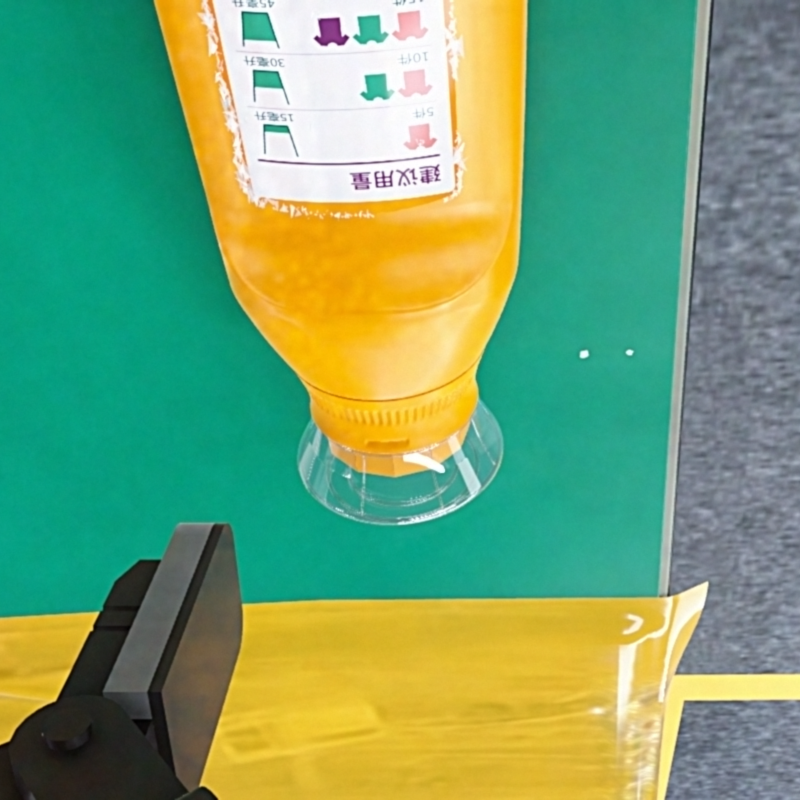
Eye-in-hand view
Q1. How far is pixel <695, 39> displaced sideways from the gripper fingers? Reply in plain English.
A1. About 4.9 centimeters to the right.

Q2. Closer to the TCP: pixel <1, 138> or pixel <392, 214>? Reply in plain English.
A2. pixel <392, 214>

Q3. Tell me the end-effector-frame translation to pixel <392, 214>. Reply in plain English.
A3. You'd move 2.8 centimeters to the left, 1.6 centimeters up and 11.4 centimeters forward.

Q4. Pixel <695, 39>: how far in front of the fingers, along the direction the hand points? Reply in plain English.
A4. 16.9 centimeters from the fingertips.

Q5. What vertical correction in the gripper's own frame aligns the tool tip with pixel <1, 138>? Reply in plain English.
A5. Move 1.8 centimeters up.

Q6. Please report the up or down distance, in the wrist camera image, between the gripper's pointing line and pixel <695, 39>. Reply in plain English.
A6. Just 4.6 centimeters up.

